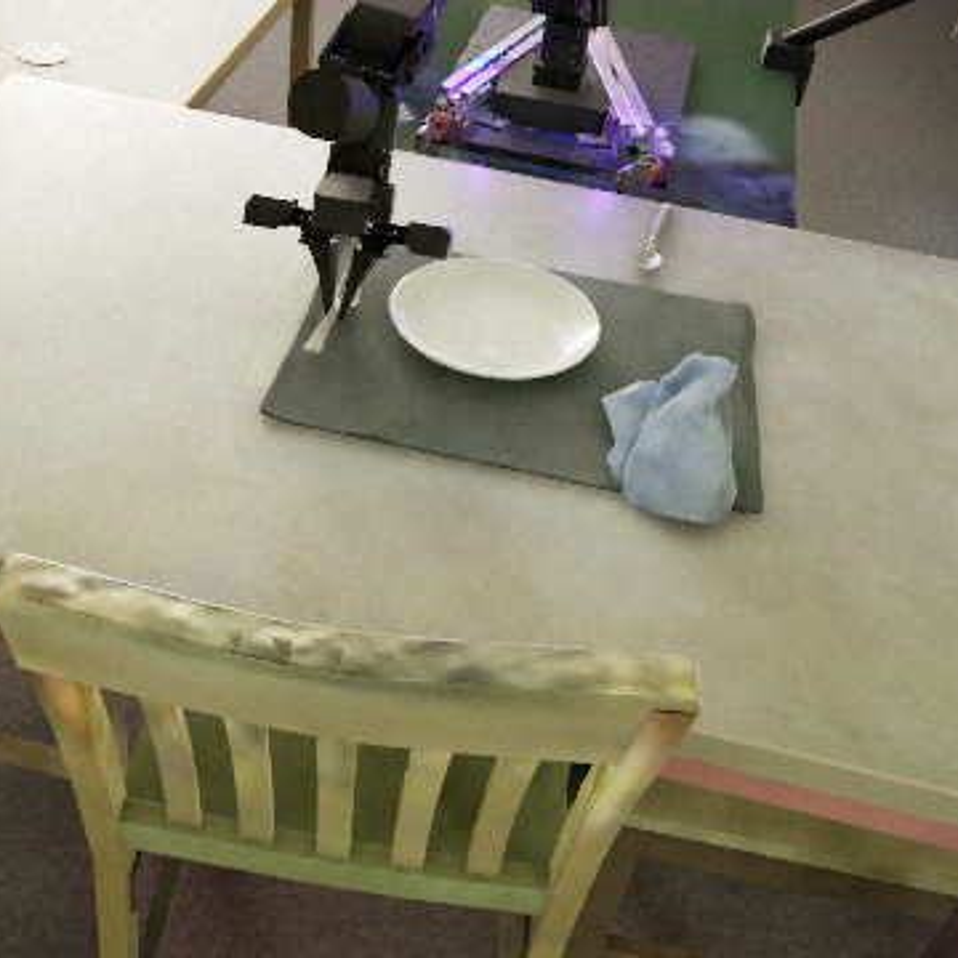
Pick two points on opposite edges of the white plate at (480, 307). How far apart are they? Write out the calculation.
Real size ≈ 19.7 cm
Opposite edges: (391, 318), (598, 318)
Size in the image = 598 - 391 = 207 px
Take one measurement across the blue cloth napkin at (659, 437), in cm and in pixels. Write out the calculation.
Real size ≈ 9.6 cm
Opposite edges: (615, 437), (731, 437)
Size in the image = 731 - 615 = 116 px
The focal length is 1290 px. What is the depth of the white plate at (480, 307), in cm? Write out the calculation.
Distance from the camera = focal length * real size / size in the image = 1290 * 19.7 / 207 = 122.8 cm
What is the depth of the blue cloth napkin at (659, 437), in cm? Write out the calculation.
Distance from the camera = focal length * real size / size in the image = 1290 * 9.6 / 116 = 106.8 cm
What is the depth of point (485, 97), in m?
1.584
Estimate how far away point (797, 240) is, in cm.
142.2
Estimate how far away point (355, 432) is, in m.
1.083
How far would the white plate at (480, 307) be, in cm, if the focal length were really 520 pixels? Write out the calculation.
Distance from the camera = focal length * real size / size in the image = 520 * 19.7 / 207 = 49.5 cm
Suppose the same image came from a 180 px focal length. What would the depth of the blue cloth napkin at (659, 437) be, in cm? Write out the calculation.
Distance from the camera = focal length * real size / size in the image = 180 * 9.6 / 116 = 14.9 cm
